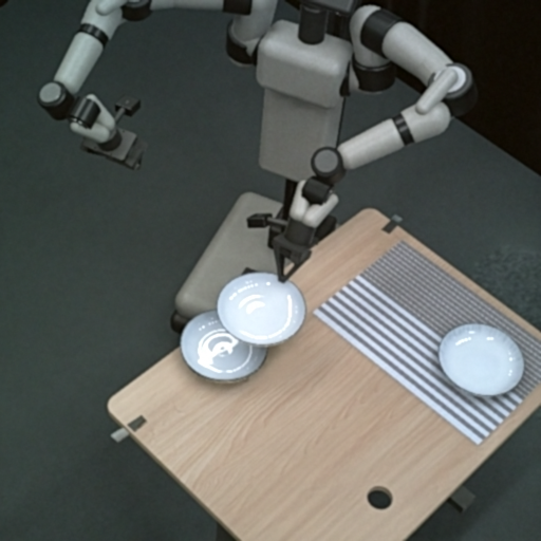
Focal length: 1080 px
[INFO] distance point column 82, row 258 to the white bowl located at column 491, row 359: 5 feet
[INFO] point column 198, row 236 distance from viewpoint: 11 feet
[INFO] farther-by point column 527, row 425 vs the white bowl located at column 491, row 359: 2 feet
